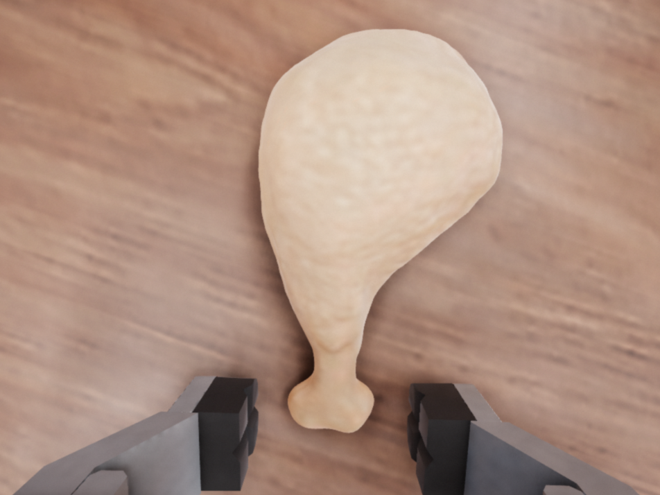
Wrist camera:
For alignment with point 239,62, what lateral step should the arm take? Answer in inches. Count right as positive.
-1
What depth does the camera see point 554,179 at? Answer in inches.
4
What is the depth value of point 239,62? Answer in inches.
4
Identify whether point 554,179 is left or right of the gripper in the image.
right
